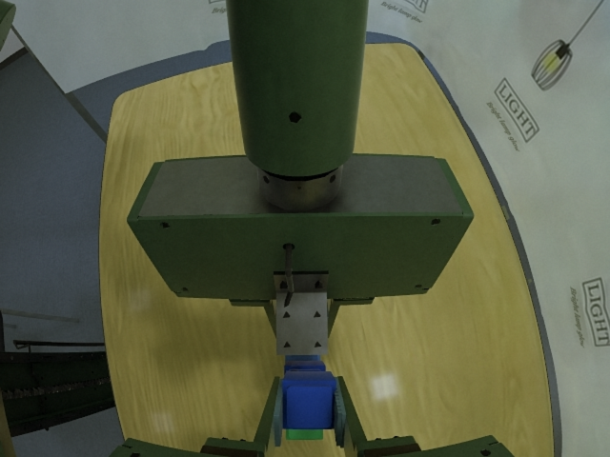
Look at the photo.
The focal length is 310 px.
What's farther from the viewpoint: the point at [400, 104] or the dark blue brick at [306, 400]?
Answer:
the point at [400, 104]
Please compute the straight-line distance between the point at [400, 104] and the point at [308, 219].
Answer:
44.2 cm
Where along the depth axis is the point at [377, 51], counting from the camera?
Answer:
52.0 cm
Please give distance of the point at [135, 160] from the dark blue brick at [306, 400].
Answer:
44.5 cm
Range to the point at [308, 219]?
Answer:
12.1 cm
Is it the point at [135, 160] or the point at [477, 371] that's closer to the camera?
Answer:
the point at [477, 371]
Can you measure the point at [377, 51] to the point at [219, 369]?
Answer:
60.5 cm
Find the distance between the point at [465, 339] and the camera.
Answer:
35.4 cm
